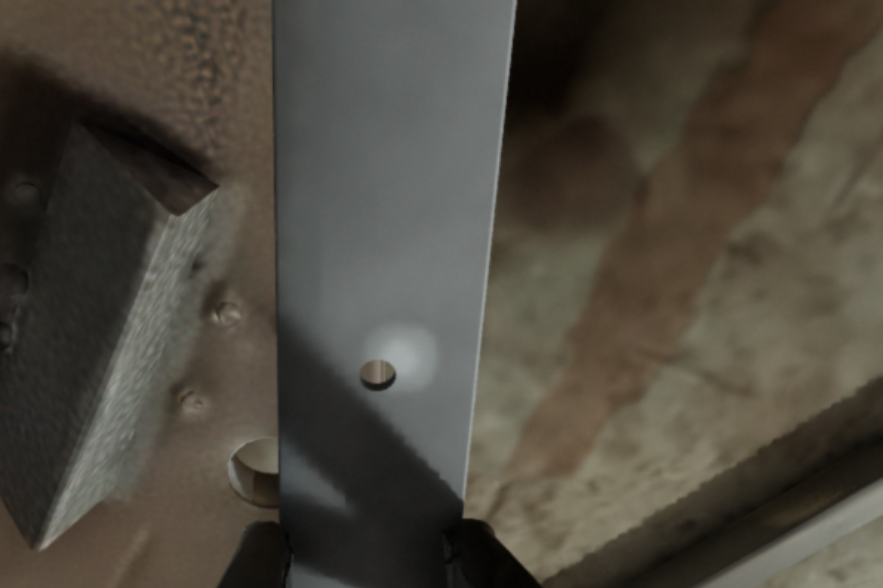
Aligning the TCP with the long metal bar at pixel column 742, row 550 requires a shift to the right.
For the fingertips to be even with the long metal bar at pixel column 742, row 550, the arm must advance 0.130m.
